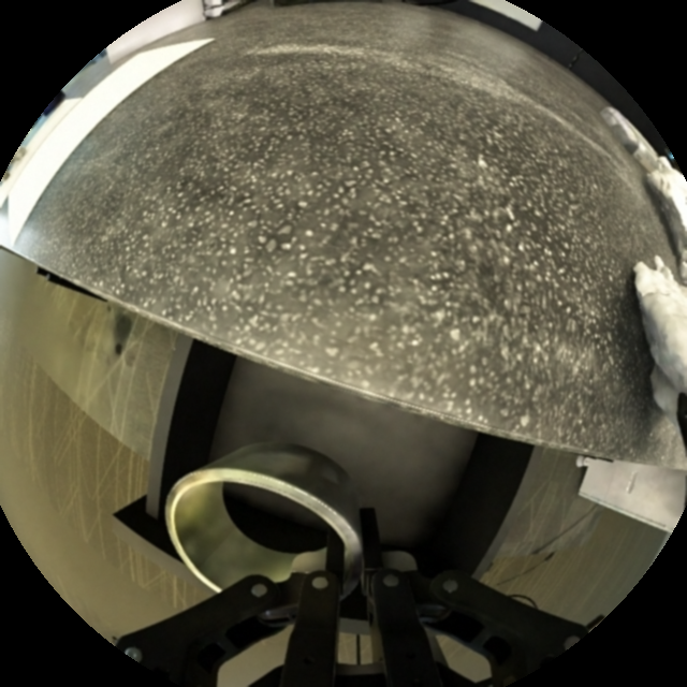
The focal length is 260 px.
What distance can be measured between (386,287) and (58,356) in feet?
6.288

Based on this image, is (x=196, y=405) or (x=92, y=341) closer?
(x=196, y=405)

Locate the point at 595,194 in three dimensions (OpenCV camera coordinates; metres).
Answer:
(0.164, -0.097, 0.093)

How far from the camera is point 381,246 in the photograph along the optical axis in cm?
8.2

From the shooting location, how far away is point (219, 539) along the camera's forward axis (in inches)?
3.99

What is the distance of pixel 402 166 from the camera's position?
87 mm

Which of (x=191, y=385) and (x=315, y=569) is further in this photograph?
(x=191, y=385)

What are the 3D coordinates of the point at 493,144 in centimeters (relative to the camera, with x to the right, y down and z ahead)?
(7.7, -10.3, 9.2)

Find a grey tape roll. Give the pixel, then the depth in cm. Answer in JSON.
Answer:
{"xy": [303, 473], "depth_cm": 9.1}

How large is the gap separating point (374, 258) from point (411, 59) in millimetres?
181

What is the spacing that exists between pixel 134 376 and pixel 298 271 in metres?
1.252

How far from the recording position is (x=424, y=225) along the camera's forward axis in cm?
8.4

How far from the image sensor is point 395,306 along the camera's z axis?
80 mm

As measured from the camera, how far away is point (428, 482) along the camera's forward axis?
0.220 metres

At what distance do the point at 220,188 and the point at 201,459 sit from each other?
8.73 inches

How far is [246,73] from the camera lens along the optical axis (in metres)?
0.097

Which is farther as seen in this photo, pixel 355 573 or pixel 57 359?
pixel 57 359

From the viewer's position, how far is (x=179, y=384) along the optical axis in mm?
144
